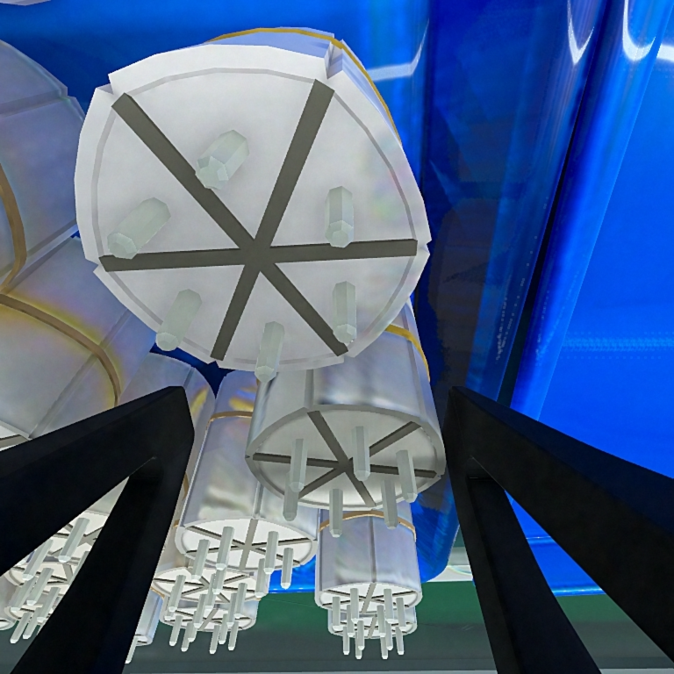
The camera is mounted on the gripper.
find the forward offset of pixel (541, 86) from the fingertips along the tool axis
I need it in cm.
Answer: Looks like 1.0 cm.
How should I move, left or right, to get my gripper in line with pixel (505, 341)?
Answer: Looks like right.
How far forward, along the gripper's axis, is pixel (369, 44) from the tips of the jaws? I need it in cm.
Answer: 3.2 cm in the pointing direction.
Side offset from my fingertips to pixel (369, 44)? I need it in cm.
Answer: Just about 1.1 cm right.
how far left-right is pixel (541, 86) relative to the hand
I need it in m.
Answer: 0.038 m right.
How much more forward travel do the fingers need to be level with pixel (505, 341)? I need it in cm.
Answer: That'd be 2.0 cm.
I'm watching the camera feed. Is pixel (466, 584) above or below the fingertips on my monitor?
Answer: In the photo, pixel (466, 584) is below the fingertips.
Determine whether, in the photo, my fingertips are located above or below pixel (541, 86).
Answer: The fingertips appear below pixel (541, 86) in the photo.
